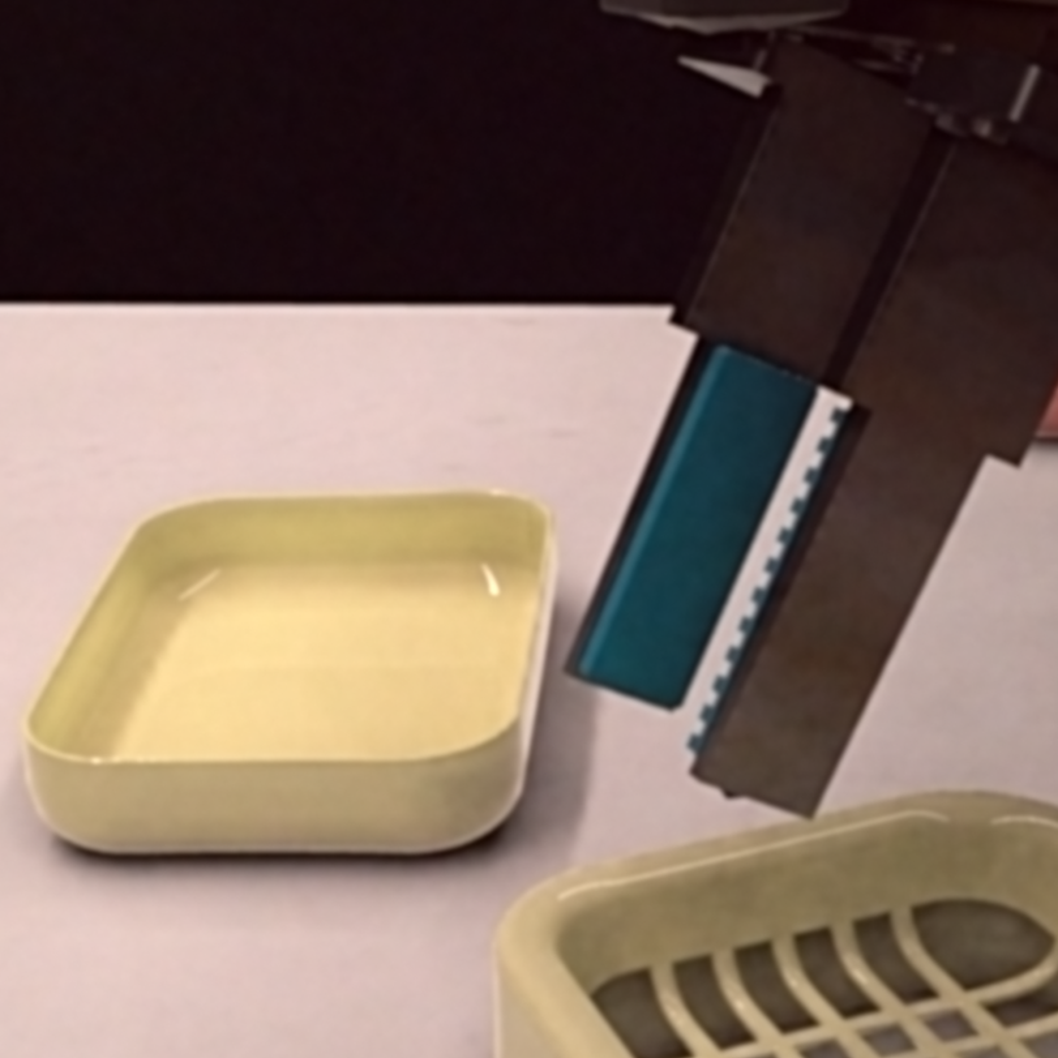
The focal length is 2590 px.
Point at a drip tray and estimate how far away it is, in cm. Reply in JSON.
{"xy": [225, 703], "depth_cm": 47.6}
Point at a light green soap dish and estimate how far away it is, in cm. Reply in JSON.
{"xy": [906, 883], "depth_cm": 35.0}
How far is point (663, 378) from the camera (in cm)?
63.7
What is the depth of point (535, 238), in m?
1.674
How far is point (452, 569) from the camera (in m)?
0.519
